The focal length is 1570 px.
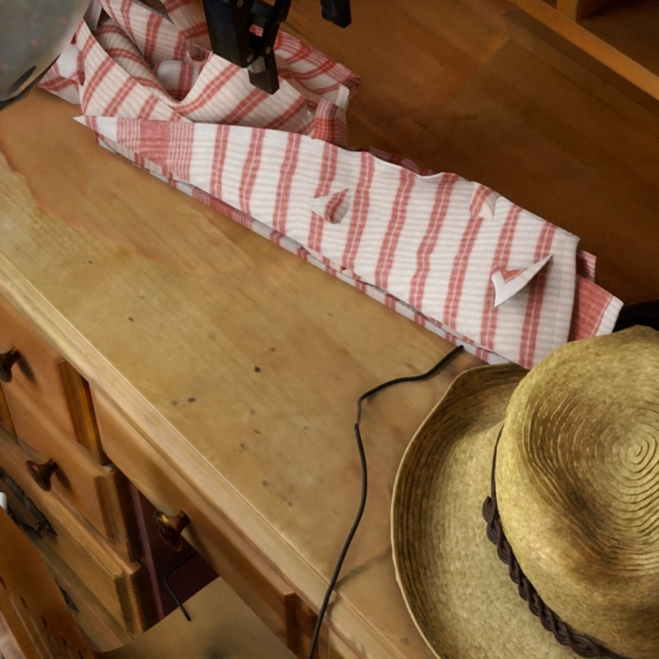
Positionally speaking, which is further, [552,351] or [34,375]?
[34,375]

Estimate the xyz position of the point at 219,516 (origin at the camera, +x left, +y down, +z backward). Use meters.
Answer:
(0.075, 0.127, -1.070)

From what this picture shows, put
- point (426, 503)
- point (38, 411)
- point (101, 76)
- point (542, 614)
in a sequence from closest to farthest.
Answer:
point (542, 614) → point (426, 503) → point (101, 76) → point (38, 411)

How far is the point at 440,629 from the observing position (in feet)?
3.128

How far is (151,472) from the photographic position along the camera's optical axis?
3.699 feet

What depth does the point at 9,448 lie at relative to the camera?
148.1cm

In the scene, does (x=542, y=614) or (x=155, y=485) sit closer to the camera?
(x=542, y=614)

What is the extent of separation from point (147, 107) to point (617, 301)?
38.0cm

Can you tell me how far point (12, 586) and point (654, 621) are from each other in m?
0.402

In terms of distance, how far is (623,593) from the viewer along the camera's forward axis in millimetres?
861

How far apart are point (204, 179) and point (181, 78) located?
11.3 cm

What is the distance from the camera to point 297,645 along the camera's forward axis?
3.569ft

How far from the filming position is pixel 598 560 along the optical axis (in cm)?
84.9

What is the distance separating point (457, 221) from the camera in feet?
3.530

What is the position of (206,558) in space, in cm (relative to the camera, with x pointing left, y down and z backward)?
(8.8, 16.5, -113.3)

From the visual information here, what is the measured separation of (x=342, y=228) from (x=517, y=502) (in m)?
0.294

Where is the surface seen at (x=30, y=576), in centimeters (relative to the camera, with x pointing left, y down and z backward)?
(20.5, 16.9, -107.6)

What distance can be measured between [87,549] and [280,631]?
0.390 metres

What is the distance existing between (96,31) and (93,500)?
391mm

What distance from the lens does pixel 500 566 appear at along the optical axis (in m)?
0.959

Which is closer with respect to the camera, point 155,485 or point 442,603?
point 442,603

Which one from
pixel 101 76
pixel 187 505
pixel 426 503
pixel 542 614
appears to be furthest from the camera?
pixel 101 76

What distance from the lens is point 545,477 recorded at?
0.874 m
